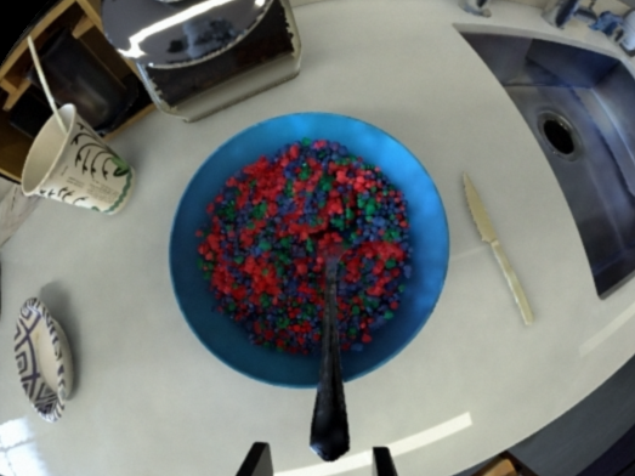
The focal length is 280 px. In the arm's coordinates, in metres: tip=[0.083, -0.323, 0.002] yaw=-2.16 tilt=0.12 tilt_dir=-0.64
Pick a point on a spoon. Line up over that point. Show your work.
Spoon: at (329, 429)
Where the gripper would land: (327, 435)
Offset right in the image ≈ 0.001 m
Offset up in the image ≈ 0.003 m
Image right, in the arm's axes = (cos(yaw), sin(yaw)) = (cos(-2.16), sin(-2.16)) = (-0.556, -0.831)
Image up, in the arm's axes = (-sin(yaw), cos(yaw)) = (0.831, -0.556)
Move = offset right × image right + offset up × image up = 0.001 × (-0.556, -0.831) + 0.003 × (0.831, -0.556) = (0.002, -0.002) m
Target = tip + move = (0.083, -0.323) + (0.002, -0.002) = (0.085, -0.325) m
Length of the move = √(0.002² + (-0.002)²) = 0.003 m
Lined up before the move (within 0.02 m)? 0.003 < 0.02, so yes
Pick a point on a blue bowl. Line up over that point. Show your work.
Blue bowl: at (395, 159)
Where the gripper would land: (327, 435)
Offset right in the image ≈ 0.042 m
Offset up in the image ≈ 0.163 m
Image right, in the arm's axes = (cos(yaw), sin(yaw)) = (cos(-2.16), sin(-2.16)) = (-0.556, -0.831)
Image up, in the arm's axes = (-sin(yaw), cos(yaw)) = (0.831, -0.556)
Move = offset right × image right + offset up × image up = 0.042 × (-0.556, -0.831) + 0.163 × (0.831, -0.556) = (0.112, -0.126) m
Target = tip + move = (0.083, -0.323) + (0.112, -0.126) = (0.195, -0.449) m
Length of the move = √(0.112² + (-0.126)²) = 0.169 m
Lined up before the move (within 0.02 m)? 0.169 ≥ 0.02, so no
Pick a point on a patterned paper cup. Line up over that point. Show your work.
Patterned paper cup: at (71, 173)
Where the gripper would land: (327, 435)
Offset right in the image ≈ -0.218 m
Offset up in the image ≈ 0.167 m
Image right, in the arm's axes = (cos(yaw), sin(yaw)) = (cos(-2.16), sin(-2.16)) = (-0.556, -0.831)
Image up, in the arm's axes = (-sin(yaw), cos(yaw)) = (0.831, -0.556)
Move = offset right × image right + offset up × image up = -0.218 × (-0.556, -0.831) + 0.167 × (0.831, -0.556) = (0.260, 0.088) m
Target = tip + move = (0.083, -0.323) + (0.260, 0.088) = (0.343, -0.235) m
Length of the move = √(0.260² + 0.088²) = 0.274 m
Lined up before the move (within 0.02 m)? 0.274 ≥ 0.02, so no
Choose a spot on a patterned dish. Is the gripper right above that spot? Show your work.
Patterned dish: at (38, 327)
Where the gripper would land: (327, 435)
Offset right in the image ≈ -0.403 m
Offset up in the image ≈ 0.023 m
Image right, in the arm's axes = (cos(yaw), sin(yaw)) = (cos(-2.16), sin(-2.16)) = (-0.556, -0.831)
Image up, in the arm's axes = (-sin(yaw), cos(yaw)) = (0.831, -0.556)
Move = offset right × image right + offset up × image up = -0.403 × (-0.556, -0.831) + 0.023 × (0.831, -0.556) = (0.243, 0.322) m
Target = tip + move = (0.083, -0.323) + (0.243, 0.322) = (0.326, -0.001) m
Length of the move = √(0.243² + 0.322²) = 0.403 m
Lined up (within 0.02 m)? 0.403 ≥ 0.02, so no
